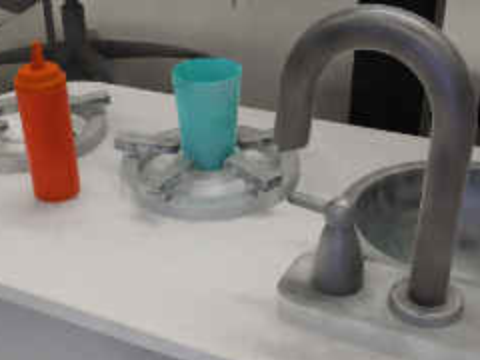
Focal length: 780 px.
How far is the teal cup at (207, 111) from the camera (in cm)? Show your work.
True size ≈ 8.0 cm
Endpoints: (207, 58), (207, 171)
Size in pixels = 171 - 58 = 113 px
Depth = focal length × true size / size in pixels = 780 × 8.0 / 113 = 55.2 cm
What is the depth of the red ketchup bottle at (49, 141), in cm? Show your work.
True size ≈ 11.0 cm
Endpoints: (33, 42), (60, 201)
Size in pixels = √((60 - 33)² + (201 - 42)²) = 161 px
Depth = focal length × true size / size in pixels = 780 × 11.0 / 161 = 53.3 cm
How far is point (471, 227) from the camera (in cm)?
56.7
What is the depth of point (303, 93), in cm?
38.4
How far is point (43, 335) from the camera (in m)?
0.499
